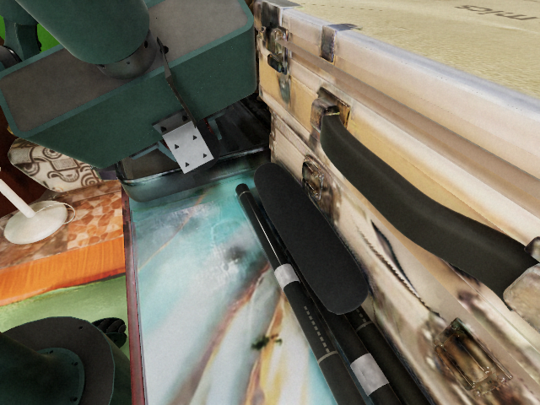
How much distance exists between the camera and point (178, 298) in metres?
0.321

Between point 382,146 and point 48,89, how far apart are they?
0.203m

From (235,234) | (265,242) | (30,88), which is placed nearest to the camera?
(30,88)

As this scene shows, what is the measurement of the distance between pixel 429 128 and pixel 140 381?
307 mm

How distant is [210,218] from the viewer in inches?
16.28

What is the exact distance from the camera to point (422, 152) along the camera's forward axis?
5.95 inches

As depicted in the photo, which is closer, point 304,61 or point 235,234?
point 304,61

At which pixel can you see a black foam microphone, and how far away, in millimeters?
(291, 213), 318 millimeters

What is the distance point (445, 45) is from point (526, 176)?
103 millimetres

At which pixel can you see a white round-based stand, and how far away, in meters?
(41, 226), 1.410 meters

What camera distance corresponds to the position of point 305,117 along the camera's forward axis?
26.6cm

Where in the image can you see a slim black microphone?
[411,391]

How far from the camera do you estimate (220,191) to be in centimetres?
45.6

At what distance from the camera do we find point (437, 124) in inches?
5.46

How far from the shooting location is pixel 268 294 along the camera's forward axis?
32.4 centimetres

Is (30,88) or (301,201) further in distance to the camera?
(301,201)

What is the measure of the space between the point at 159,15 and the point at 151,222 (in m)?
0.296

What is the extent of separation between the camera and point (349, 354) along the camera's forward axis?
261mm

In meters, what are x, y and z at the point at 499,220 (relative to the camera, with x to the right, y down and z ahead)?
(0.100, 0.008, 0.123)

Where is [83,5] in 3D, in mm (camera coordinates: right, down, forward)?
(-74, -78, 111)
